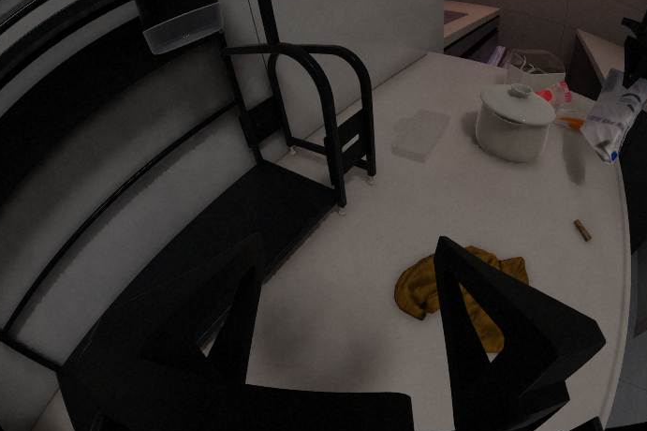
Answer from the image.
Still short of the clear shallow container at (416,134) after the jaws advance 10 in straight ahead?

Yes.

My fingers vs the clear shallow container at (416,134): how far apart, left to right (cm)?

It comes to 12.0 cm right.

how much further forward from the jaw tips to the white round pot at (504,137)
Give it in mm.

300 mm or so.

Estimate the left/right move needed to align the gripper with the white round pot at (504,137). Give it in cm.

I'd say 24.5 cm right.

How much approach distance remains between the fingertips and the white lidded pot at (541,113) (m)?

Looks like 0.284 m.

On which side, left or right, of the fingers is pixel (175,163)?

Left, judging by the image.

